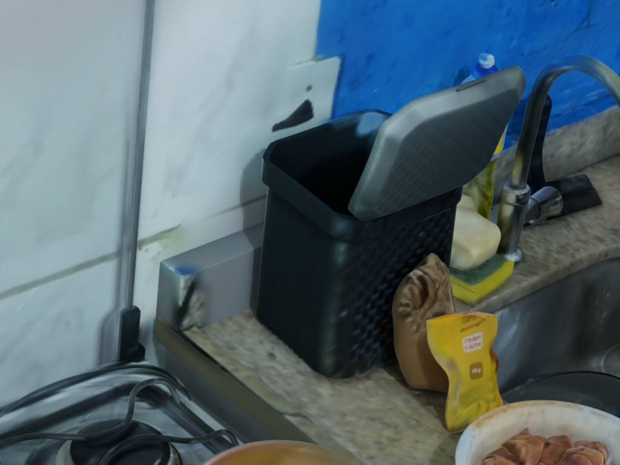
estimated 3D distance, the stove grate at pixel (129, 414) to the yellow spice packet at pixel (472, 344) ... 1.1 feet
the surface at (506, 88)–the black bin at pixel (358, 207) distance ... 0.6 feet
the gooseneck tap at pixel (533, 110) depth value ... 6.4 feet
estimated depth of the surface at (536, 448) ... 5.6 feet
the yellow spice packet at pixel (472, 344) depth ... 5.9 feet
